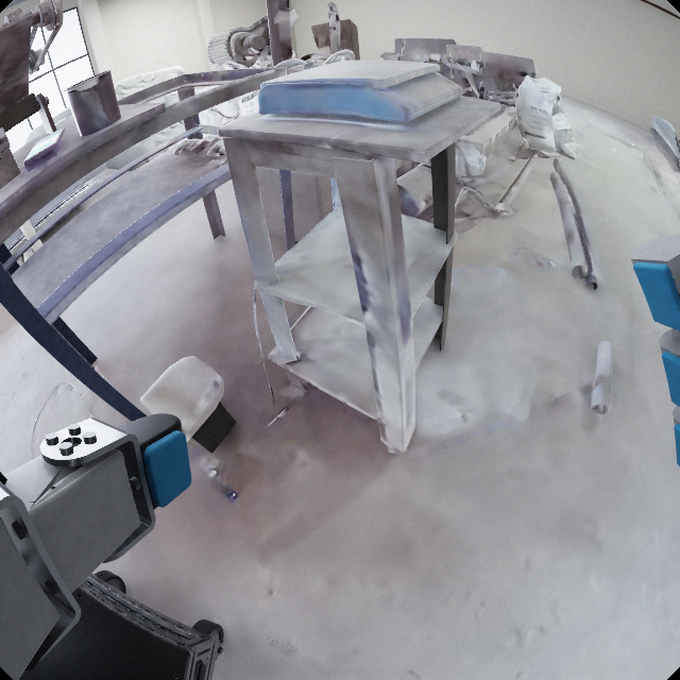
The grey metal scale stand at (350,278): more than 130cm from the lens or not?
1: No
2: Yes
1
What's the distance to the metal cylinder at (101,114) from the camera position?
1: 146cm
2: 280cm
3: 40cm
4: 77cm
3
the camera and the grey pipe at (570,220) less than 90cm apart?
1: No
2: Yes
1
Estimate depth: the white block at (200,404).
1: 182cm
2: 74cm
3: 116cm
2
